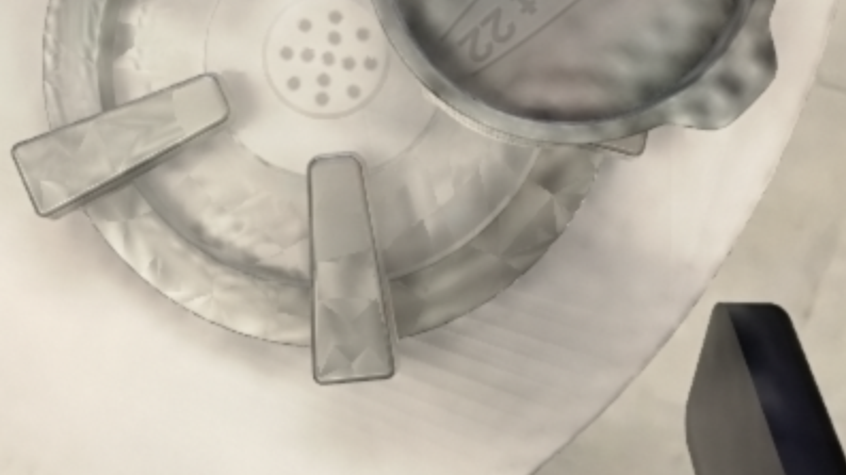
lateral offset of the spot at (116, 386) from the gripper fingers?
5.1 cm left.
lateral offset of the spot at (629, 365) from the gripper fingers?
6.7 cm right.
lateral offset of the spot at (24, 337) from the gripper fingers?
7.3 cm left.
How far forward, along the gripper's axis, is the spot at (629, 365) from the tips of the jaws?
8.0 cm.
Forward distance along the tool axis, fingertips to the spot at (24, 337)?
9.2 cm.
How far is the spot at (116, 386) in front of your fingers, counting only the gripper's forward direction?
8.3 cm.
